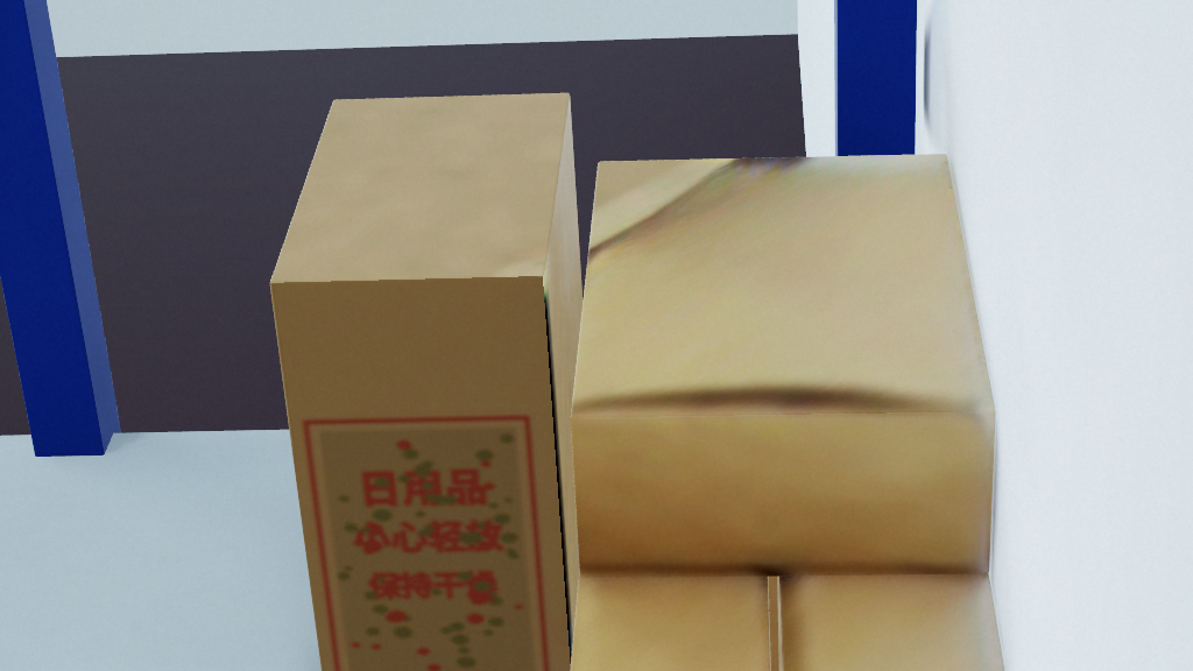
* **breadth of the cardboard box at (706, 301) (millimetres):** 120
